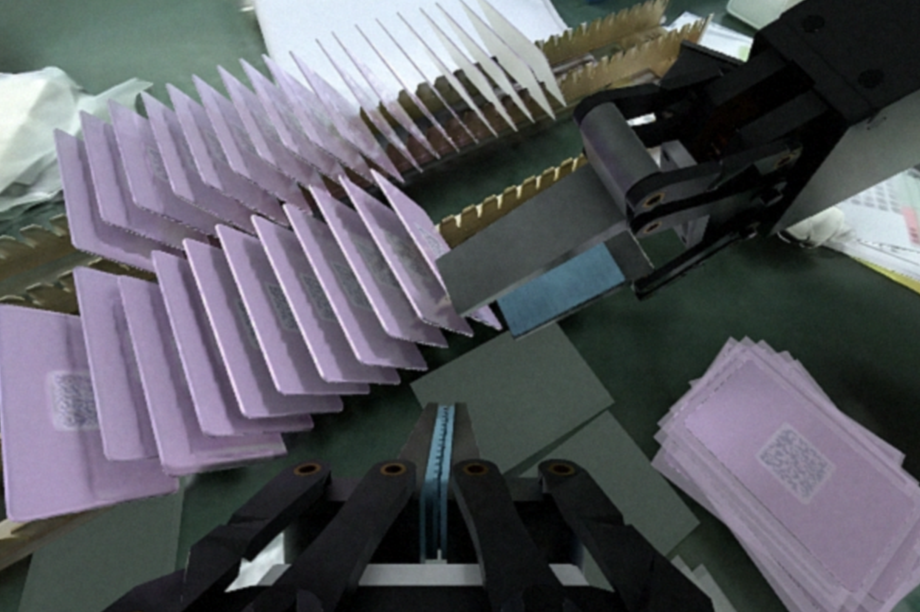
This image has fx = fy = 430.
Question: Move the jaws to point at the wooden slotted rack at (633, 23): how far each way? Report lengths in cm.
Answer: 14.8 to the right, 27.0 up

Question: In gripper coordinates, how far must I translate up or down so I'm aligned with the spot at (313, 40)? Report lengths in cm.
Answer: 25.8 up

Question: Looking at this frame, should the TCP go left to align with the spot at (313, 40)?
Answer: Yes

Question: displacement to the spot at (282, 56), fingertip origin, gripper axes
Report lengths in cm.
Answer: 14.4 to the left, 24.1 up, 19.6 forward

